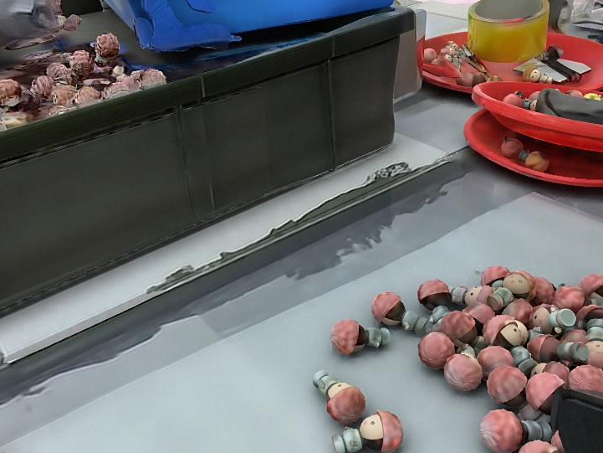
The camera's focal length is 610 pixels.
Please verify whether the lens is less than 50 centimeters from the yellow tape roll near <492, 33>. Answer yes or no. No
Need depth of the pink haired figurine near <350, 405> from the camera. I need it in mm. 290 millimeters
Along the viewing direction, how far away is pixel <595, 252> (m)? 0.414 meters
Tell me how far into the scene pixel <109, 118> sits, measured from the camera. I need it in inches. 14.7 inches
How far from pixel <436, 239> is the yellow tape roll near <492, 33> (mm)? 362 millimeters
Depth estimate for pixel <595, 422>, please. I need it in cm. 7.3 centimeters
